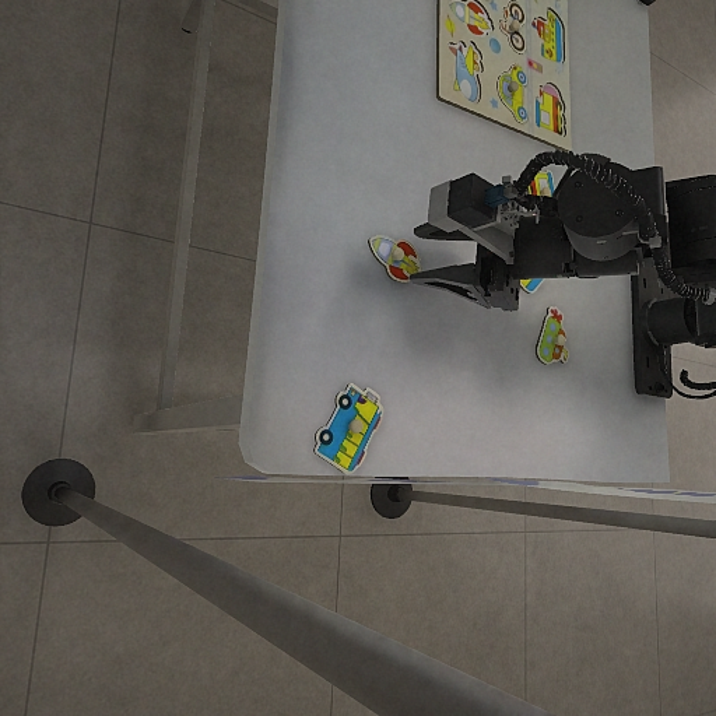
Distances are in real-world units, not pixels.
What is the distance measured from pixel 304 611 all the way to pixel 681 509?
7.216 feet

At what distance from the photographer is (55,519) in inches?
42.23

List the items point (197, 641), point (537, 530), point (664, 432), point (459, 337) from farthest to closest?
1. point (537, 530)
2. point (197, 641)
3. point (664, 432)
4. point (459, 337)

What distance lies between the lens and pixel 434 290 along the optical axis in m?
0.646

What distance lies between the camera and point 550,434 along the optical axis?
711 millimetres

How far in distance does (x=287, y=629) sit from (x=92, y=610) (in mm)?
1011

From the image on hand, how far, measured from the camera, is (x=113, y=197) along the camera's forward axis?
120.6 centimetres

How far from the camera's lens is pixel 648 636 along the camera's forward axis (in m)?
1.911

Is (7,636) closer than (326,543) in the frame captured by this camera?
Yes

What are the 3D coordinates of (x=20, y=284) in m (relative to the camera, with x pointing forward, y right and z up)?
(1.098, -0.615, 0.134)

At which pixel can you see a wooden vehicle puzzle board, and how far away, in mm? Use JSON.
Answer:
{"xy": [459, 86], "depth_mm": 701}

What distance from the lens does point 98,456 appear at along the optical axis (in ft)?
3.713

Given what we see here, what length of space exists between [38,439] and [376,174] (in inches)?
32.36

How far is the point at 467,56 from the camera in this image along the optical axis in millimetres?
715

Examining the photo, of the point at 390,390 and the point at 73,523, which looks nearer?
the point at 390,390

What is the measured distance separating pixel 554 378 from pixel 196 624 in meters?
0.877

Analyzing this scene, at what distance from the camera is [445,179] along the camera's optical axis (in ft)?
2.213

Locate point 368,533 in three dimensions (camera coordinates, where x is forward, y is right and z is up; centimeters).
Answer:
(141.9, 2.5, -41.3)
